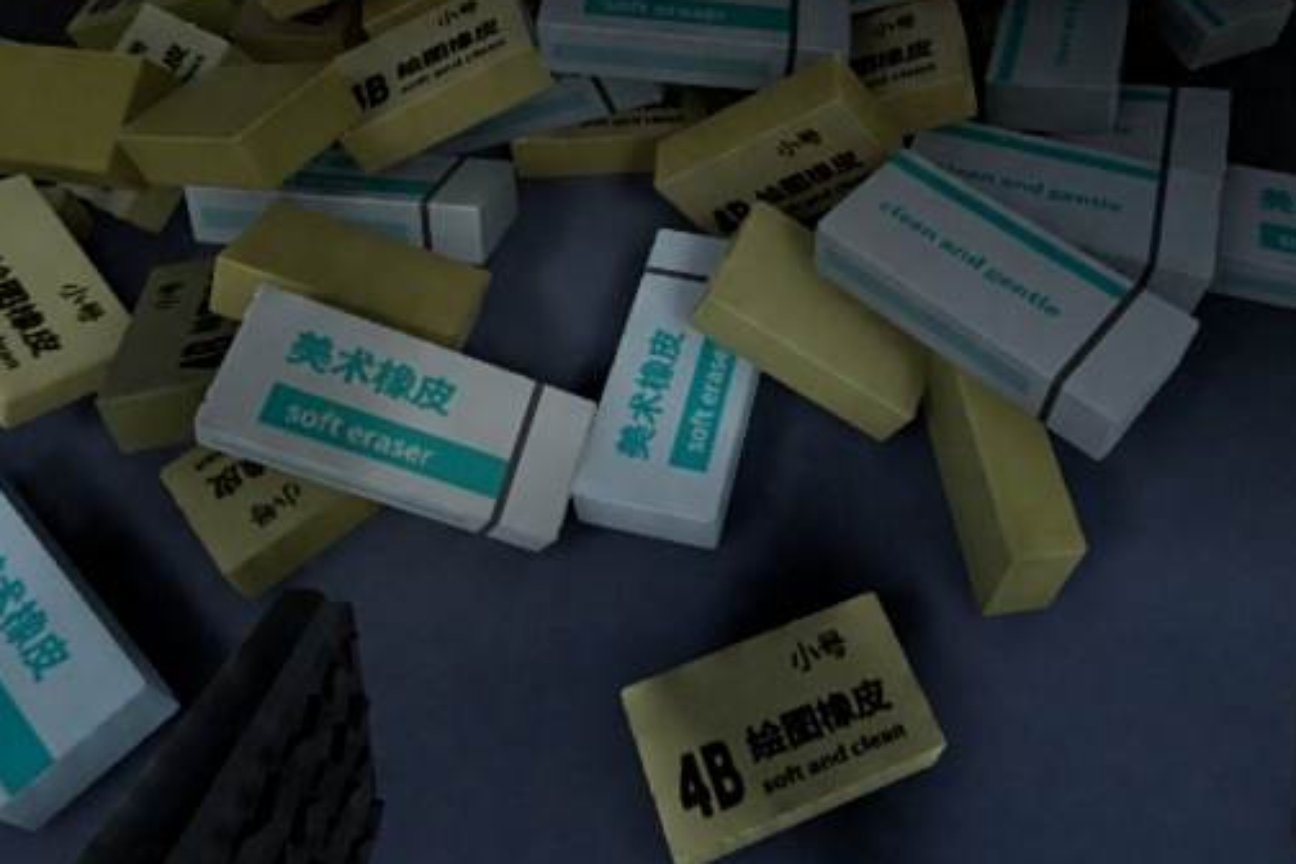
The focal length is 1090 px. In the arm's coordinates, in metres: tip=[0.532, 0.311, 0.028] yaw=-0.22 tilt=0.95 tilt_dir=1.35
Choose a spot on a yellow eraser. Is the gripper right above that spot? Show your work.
Yellow eraser: at (731, 718)
Spot straight below the gripper: (804, 831)
Offset right in the image ≈ -0.010 m
Offset up in the image ≈ 0.012 m
Image right, in the arm's axes = (cos(yaw), sin(yaw)) = (cos(-0.22), sin(-0.22)) = (0.976, -0.218)
Image up, in the arm's axes = (-sin(yaw), cos(yaw)) = (0.218, 0.976)
Move = offset right · image right + offset up · image up = -0.010 · (0.976, -0.218) + 0.012 · (0.218, 0.976) = (-0.007, 0.014) m
Goal = tip + move = (0.532, 0.311) + (-0.007, 0.014) = (0.525, 0.325) m
Distance to move = √((-0.007)² + 0.014²) = 0.016 m
Lined up (within 0.02 m)? 0.016 < 0.02, so yes
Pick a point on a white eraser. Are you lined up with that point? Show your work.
White eraser: at (477, 448)
Spot straight below the gripper: (804, 831)
Offset right in the image ≈ -0.046 m
Offset up in the image ≈ 0.047 m
Image right, in the arm's axes = (cos(yaw), sin(yaw)) = (cos(-0.22), sin(-0.22)) = (0.976, -0.218)
Image up, in the arm's axes = (-sin(yaw), cos(yaw)) = (0.218, 0.976)
Move = offset right · image right + offset up · image up = -0.046 · (0.976, -0.218) + 0.047 · (0.218, 0.976) = (-0.035, 0.056) m
Goal = tip + move = (0.532, 0.311) + (-0.035, 0.056) = (0.497, 0.367) m
Distance to move = √((-0.035)² + 0.056²) = 0.066 m
Lined up (within 0.02 m)? 0.066 ≥ 0.02, so no
